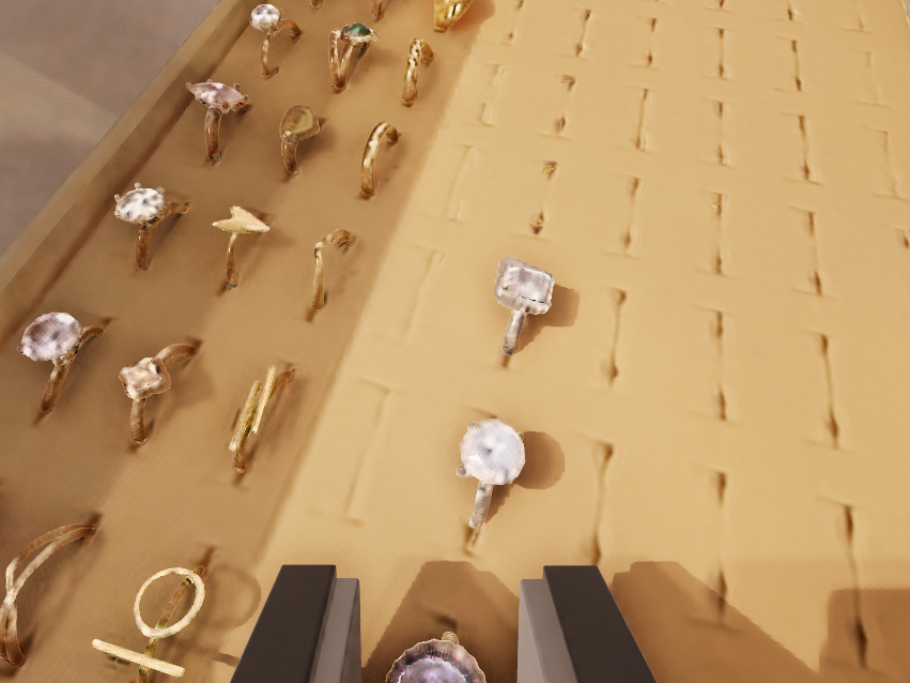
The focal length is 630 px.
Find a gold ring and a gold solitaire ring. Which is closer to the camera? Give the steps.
Gold ring: at (350, 31), depth ≈ 16.6 cm
Gold solitaire ring: at (54, 331), depth ≈ 10.9 cm
Depths: 10.9 < 16.6
Closer: gold solitaire ring
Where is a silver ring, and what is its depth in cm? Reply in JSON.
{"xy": [450, 672], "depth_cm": 8.0}
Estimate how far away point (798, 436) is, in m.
0.112
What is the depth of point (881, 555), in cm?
10.0
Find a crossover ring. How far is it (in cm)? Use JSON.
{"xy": [71, 533], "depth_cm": 9.7}
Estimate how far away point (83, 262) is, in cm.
13.4
